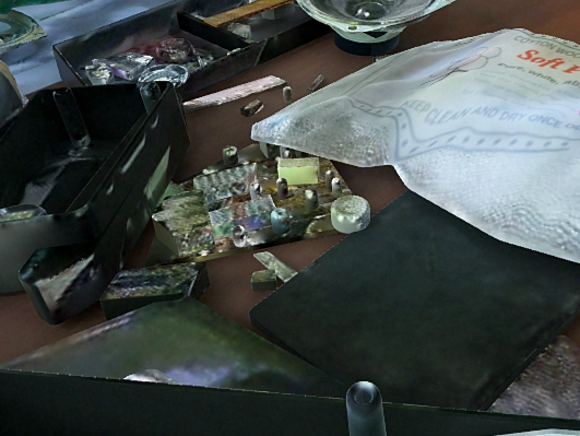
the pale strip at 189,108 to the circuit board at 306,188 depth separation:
2.6 inches.
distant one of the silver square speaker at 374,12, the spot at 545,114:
The silver square speaker at 374,12.
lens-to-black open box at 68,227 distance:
11.9 inches.
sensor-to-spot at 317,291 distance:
12.0 inches.
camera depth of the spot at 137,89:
14.8 inches.
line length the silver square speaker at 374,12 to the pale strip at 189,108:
4.8 inches.
